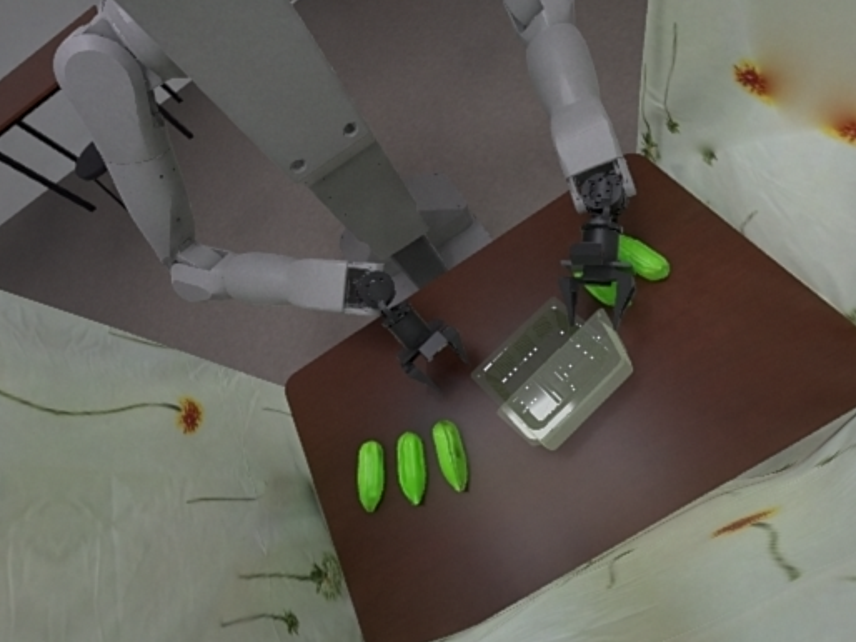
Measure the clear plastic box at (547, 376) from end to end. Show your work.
True size ≈ 22.4 cm
Endpoints: (504, 420), (607, 317)
Apparent size = √((607 − 504)² + (420 − 317)²) = 146 px
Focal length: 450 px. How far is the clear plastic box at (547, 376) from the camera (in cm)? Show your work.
Distance = focal length × true size ÷ apparent size = 450 × 22.4 ÷ 146 = 69.0 cm
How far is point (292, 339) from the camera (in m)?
2.06
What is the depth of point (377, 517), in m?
0.89
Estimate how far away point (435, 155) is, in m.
2.21
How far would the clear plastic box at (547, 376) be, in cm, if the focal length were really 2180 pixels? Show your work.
Distance = focal length × true size ÷ apparent size = 2180 × 22.4 ÷ 146 = 334.5 cm
